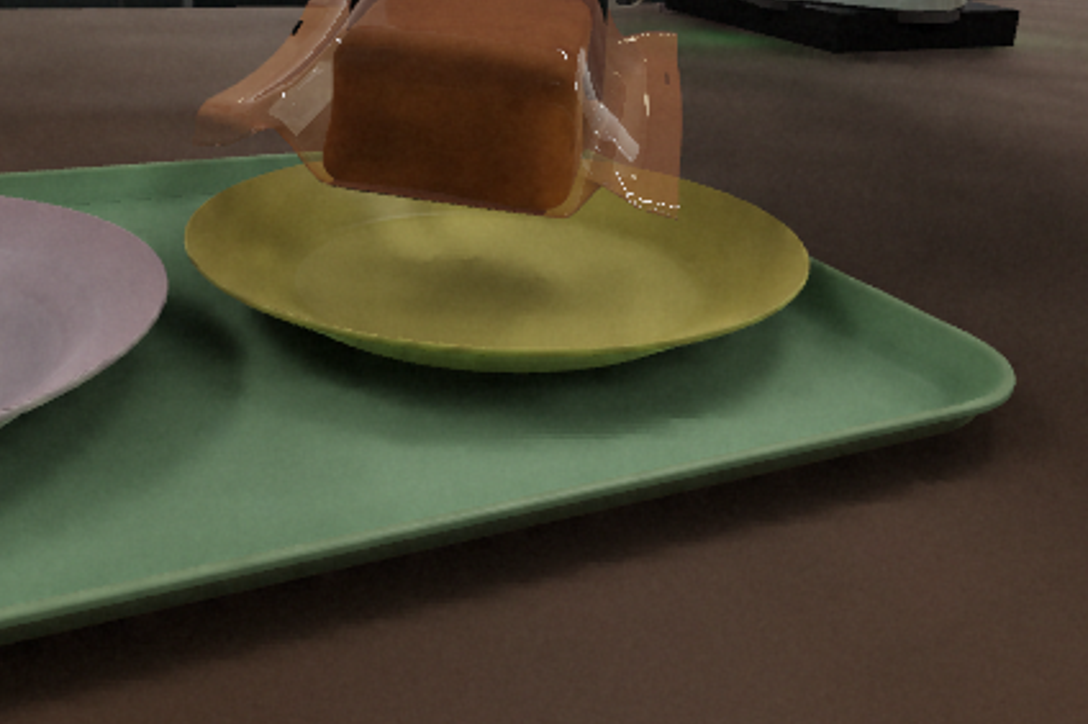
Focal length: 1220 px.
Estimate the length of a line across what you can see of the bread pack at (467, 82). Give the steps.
Actual size ≈ 12.1 cm
Opposite edges: (272, 54), (682, 113)
Size in pixels = √((682 - 272)² + (113 - 54)²) = 414 px
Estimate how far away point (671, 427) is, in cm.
29.5
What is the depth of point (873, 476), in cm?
28.2
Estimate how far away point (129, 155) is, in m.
0.514
